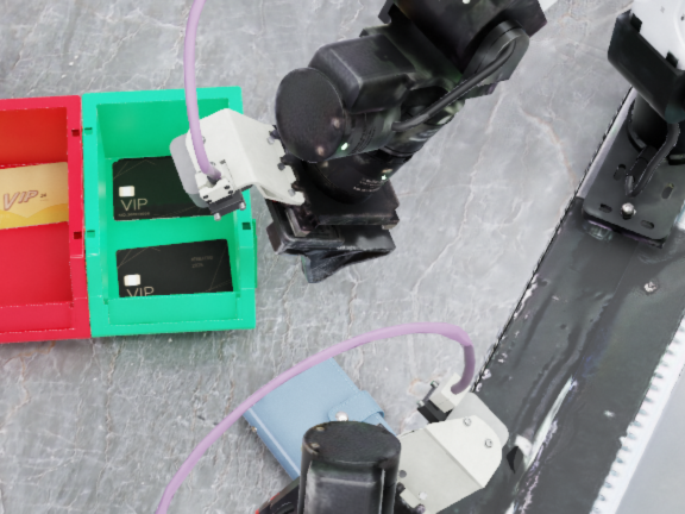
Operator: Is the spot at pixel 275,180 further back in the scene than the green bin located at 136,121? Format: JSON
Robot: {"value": false}
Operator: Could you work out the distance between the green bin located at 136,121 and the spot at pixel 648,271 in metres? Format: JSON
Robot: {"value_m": 0.41}
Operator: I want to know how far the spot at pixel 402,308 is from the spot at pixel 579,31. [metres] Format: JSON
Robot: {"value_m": 0.30}
